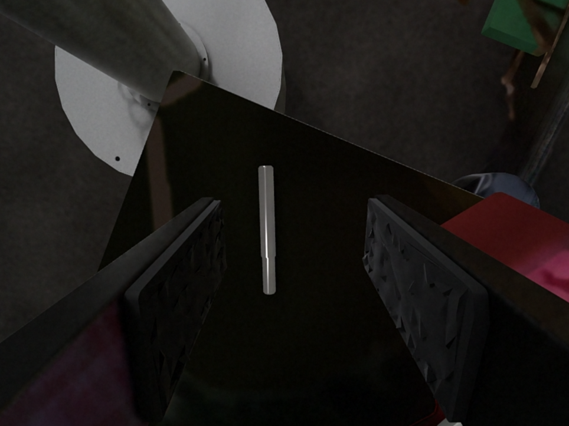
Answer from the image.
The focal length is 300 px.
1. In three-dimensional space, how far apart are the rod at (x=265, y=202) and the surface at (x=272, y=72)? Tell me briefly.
roughly 540 mm
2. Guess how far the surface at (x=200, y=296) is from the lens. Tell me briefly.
65 mm, roughly.
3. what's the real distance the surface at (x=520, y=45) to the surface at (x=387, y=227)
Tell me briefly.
Around 901 mm.
